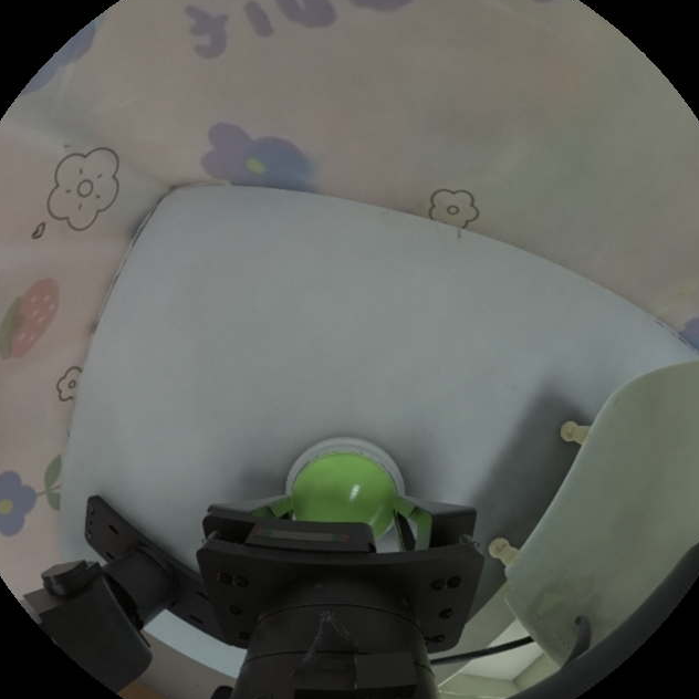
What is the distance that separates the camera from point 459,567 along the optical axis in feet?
0.241

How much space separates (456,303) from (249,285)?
0.175 metres

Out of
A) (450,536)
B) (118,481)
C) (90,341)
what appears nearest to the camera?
(450,536)

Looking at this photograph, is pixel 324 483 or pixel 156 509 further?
pixel 156 509

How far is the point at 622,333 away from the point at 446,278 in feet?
0.734

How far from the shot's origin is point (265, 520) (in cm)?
9.7

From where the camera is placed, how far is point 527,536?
0.593 ft

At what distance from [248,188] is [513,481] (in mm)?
374

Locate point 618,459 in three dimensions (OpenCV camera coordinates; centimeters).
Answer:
(14.0, 5.7, 9.5)

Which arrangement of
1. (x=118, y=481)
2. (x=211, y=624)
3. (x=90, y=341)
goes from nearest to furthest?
(x=211, y=624)
(x=118, y=481)
(x=90, y=341)

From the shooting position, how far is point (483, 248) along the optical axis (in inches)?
9.29

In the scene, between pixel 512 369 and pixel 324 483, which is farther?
pixel 512 369

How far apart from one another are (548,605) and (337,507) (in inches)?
5.32

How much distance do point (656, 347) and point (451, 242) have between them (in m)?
0.306

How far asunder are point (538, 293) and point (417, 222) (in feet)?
0.433

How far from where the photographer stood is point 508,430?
20.2 cm

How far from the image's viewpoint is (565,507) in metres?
0.116

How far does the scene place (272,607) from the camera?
6.2cm

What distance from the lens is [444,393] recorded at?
21.0cm

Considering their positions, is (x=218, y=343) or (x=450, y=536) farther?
(x=218, y=343)

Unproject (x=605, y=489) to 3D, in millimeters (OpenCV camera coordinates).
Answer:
(130, 71, 92)

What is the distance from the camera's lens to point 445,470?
0.198 m

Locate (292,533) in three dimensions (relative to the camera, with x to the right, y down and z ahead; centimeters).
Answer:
(-2.1, 6.7, 8.8)
